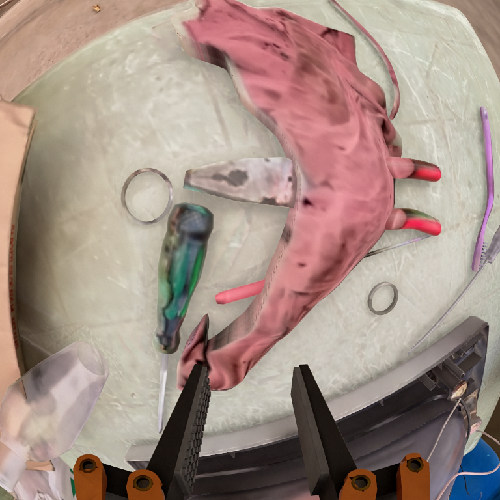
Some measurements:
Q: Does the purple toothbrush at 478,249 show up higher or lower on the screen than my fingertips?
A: The purple toothbrush at 478,249 is higher in the camera image.
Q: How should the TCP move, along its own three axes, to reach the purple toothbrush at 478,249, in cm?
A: Measured from the fingertips in the gripper's own frame, the purple toothbrush at 478,249 lies 23.1 cm to the right, 5.8 cm up and 6.8 cm forward.
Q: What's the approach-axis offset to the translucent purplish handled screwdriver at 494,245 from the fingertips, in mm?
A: Still 66 mm.
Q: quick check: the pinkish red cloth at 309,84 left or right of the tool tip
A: Hmm, right.
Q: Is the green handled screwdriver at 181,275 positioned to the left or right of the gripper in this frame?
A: Going by the photo, left.
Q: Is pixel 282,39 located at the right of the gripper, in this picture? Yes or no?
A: Yes
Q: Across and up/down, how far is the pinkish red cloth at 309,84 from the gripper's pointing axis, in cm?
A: Shift 4.1 cm to the right and 17.6 cm up.
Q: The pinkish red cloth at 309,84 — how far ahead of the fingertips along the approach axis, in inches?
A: Something like 2.2 in.
